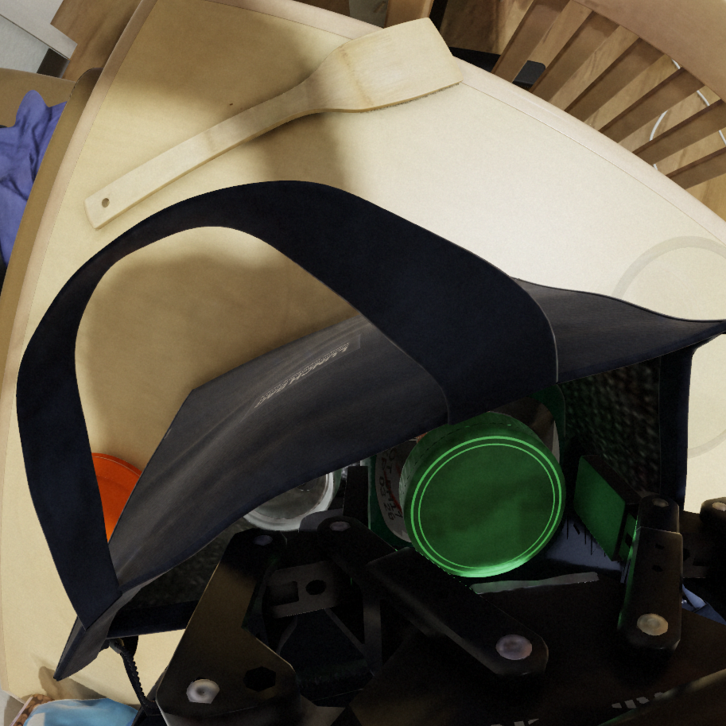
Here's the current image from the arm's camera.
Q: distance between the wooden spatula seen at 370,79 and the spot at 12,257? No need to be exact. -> 0.41 m
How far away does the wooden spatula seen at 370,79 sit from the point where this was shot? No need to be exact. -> 0.30 m
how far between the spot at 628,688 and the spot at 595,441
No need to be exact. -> 0.14 m
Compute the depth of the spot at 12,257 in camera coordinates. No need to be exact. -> 0.42 m
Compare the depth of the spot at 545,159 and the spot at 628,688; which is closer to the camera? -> the spot at 628,688
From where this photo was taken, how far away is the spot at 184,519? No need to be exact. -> 0.12 m
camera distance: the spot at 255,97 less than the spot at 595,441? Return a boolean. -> false
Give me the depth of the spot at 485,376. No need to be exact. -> 0.09 m
